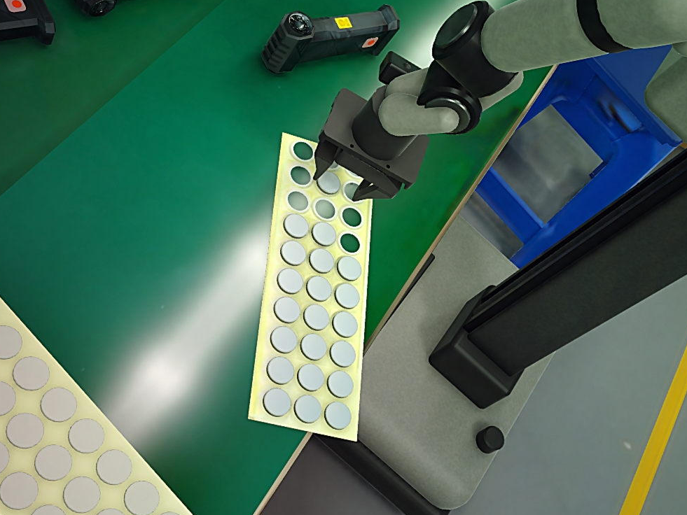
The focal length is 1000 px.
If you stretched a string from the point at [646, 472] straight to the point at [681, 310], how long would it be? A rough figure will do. Approximately 0.4 m.
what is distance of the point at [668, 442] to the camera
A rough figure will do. It's about 2.1 m away.
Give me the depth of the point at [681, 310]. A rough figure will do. Roughly 2.3 m.
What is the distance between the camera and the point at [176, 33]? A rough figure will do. Roughly 1.1 m from the viewpoint.
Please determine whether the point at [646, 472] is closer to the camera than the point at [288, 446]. no
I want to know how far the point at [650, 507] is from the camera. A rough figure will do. Maybe 2.0 m.
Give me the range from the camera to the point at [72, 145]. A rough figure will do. It's 1.0 m away.
